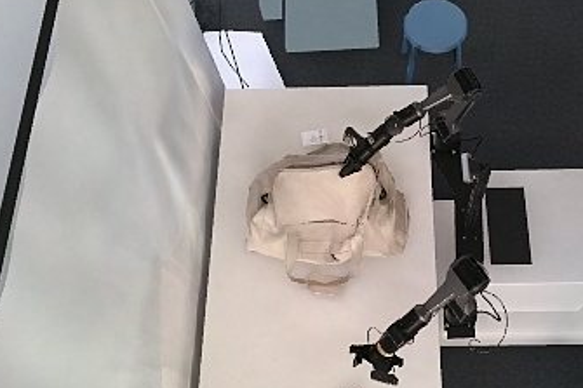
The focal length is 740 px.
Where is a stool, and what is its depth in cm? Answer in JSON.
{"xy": [423, 20], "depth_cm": 319.3}
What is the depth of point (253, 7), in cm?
378.1
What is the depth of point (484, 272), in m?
1.963
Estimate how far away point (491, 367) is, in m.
2.972
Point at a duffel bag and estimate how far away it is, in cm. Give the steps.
Location: (294, 204)
Edges: (266, 254), (391, 174)
Span in the image = √((391 − 266)² + (254 − 174)²) = 148 px
True span ≈ 47.5 cm
Distance = focal length × true span ÷ span in the image = 740 × 47.5 ÷ 148 = 237.5 cm
